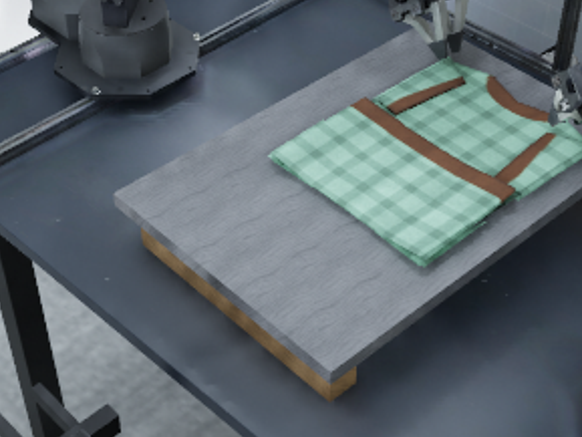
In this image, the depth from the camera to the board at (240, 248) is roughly 1.30 metres.
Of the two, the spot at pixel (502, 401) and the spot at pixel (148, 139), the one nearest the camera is the spot at pixel (502, 401).
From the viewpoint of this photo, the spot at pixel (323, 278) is 1.27 metres away.
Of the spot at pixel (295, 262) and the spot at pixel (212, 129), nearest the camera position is the spot at pixel (295, 262).
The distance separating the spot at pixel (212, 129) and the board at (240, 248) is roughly 0.34 metres.
